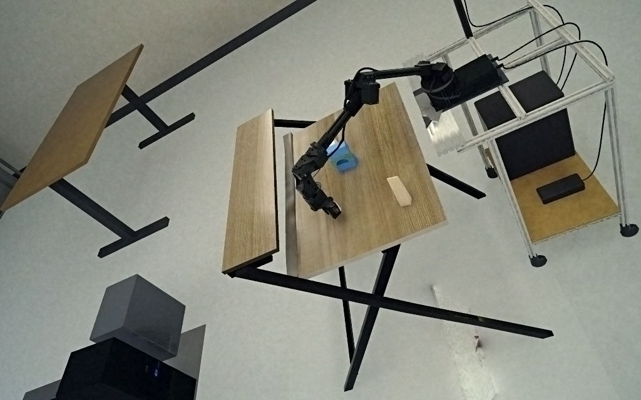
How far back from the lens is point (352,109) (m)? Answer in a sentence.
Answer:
The depth is 1.12 metres.
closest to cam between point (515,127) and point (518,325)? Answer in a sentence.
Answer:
That would be point (515,127).
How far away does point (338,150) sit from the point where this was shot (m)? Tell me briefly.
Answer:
About 1.28 metres from the camera.
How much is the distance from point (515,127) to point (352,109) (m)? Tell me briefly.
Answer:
Around 0.43 metres.
